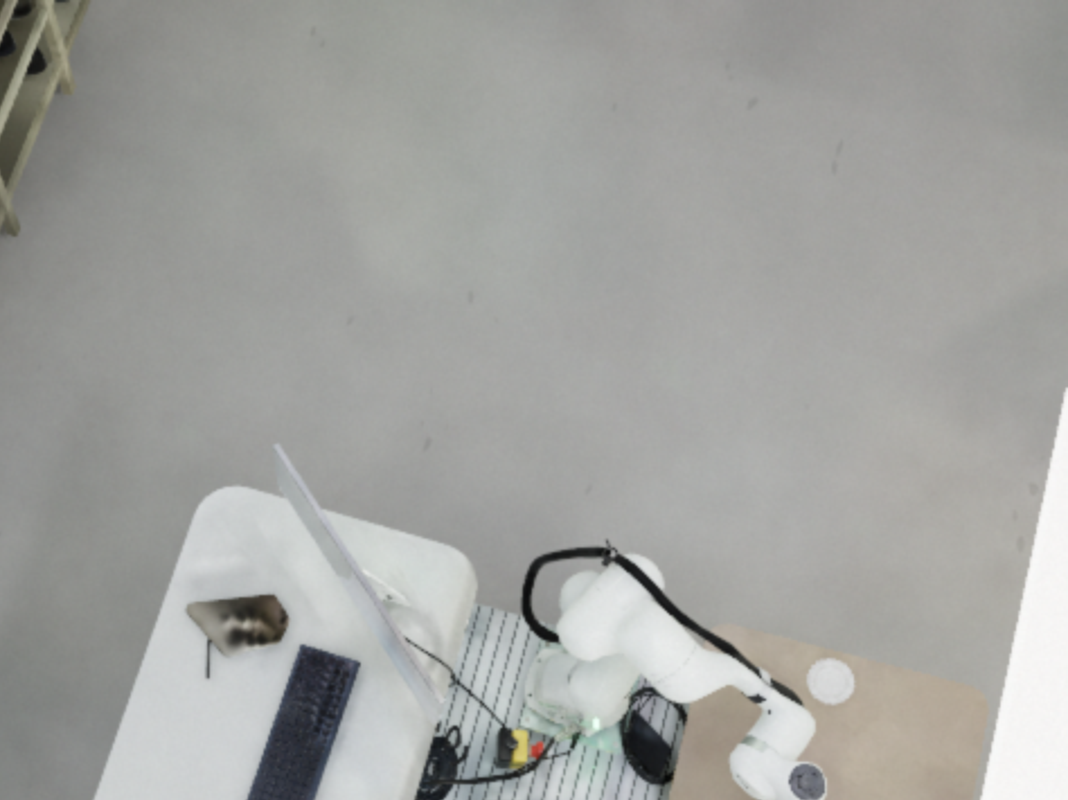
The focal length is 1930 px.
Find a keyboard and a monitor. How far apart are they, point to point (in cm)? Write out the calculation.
Keyboard: pixel (273, 794), depth ≈ 406.2 cm
Monitor: pixel (307, 510), depth ≈ 390.1 cm
Gap in the image plane ≈ 59.8 cm
Depth gap = 406.2 - 390.1 = 16.1 cm
Distance = √(gap in the image plane² + depth gap²) = √(59.8² + 16.1²) = 61.9 cm
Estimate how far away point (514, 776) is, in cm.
409.4
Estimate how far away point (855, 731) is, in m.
4.015
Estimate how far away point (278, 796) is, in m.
4.063
